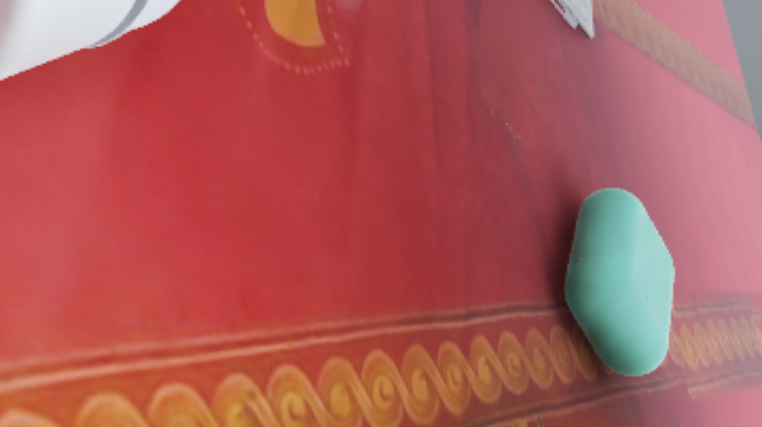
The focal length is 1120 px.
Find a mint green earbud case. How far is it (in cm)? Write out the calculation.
Pixel: (610, 292)
Edges: (619, 188), (619, 374)
Apparent span = 374 - 188 = 186 px
True span: about 5.9 cm
Distance = focal length * true span / apparent span = 1120 * 5.9 / 186 = 35.5 cm
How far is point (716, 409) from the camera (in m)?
0.427
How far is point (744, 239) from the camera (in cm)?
53.2
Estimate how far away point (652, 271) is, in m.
0.348
